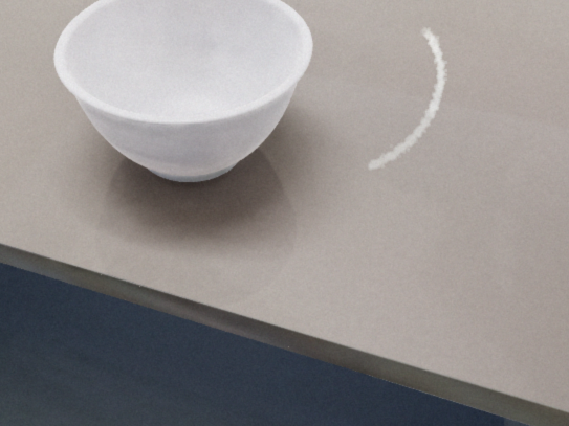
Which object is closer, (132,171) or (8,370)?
(132,171)

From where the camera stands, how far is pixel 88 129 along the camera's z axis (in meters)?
0.410

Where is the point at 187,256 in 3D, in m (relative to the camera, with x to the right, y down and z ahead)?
(-0.049, 0.022, 0.345)

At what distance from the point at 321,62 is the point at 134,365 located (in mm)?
288

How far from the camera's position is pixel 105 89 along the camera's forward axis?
15.11 inches

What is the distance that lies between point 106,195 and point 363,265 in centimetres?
14.3

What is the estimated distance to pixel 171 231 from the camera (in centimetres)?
35.6

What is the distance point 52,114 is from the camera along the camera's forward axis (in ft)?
1.372

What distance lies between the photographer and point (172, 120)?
30.7 cm

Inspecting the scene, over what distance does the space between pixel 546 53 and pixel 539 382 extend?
0.265 m

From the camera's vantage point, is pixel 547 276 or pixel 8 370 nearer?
pixel 547 276

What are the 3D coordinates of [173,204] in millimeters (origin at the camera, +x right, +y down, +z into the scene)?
(-60, -5, 370)

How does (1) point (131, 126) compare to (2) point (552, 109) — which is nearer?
(1) point (131, 126)

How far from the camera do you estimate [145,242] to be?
350mm

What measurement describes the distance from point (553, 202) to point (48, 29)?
0.352m

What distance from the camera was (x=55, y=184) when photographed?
37.6cm

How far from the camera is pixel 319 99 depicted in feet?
1.441
